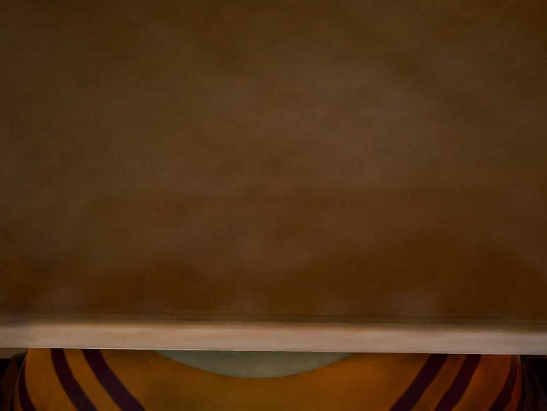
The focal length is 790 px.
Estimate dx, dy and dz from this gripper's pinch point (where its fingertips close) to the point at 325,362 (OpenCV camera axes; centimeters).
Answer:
(0.7, -0.6, -3.1)

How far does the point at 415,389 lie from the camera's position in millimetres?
108

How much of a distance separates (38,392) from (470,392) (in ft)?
0.20

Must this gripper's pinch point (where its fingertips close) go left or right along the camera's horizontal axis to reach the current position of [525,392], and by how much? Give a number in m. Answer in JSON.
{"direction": "right", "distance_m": 0.039}

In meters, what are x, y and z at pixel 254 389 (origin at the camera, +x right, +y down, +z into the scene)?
(-0.003, 0.025, 0.108)

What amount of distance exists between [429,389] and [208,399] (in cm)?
3.1

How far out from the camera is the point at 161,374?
0.355 feet

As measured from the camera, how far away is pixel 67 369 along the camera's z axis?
11.1 centimetres

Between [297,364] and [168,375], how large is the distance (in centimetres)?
1.8

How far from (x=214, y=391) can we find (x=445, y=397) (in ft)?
0.10

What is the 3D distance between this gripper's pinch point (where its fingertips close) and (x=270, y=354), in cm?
3.3

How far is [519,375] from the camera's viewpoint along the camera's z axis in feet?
0.39

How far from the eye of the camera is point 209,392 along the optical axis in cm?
10.8

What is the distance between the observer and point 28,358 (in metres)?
0.12

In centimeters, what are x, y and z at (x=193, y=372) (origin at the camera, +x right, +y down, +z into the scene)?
(-1.1, 2.3, 10.8)

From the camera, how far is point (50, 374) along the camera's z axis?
0.11 metres

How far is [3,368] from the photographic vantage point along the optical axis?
12.1 centimetres

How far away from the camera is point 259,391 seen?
0.354 feet

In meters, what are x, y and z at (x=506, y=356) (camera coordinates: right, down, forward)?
(0.035, 0.023, 0.117)

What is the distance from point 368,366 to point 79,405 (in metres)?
0.04
